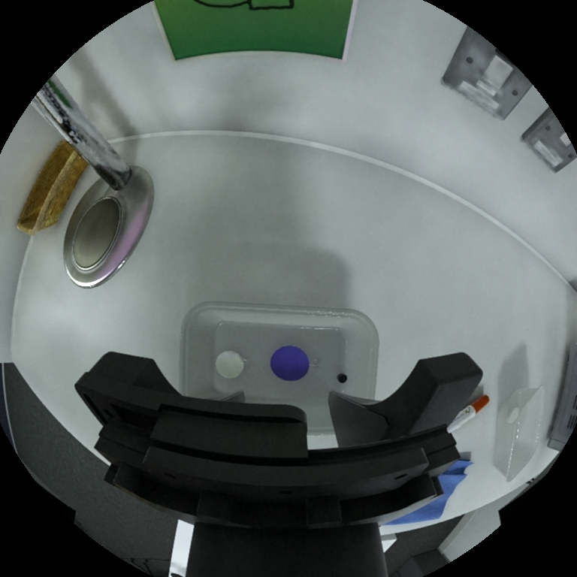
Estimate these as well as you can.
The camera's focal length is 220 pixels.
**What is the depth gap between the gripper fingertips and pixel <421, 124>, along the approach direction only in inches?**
5 inches

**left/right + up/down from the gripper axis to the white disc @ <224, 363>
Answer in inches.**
left by 3 inches, down by 1 inch

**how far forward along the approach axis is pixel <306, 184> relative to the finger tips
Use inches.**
7 inches

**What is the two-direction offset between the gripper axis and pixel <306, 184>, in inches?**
right by 1 inch, up by 6 inches

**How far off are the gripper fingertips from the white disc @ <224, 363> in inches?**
4 inches

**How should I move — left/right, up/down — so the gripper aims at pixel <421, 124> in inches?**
right by 6 inches, up by 10 inches

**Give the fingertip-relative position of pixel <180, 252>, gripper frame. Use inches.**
left by 5 inches, up by 3 inches, forward by 5 inches

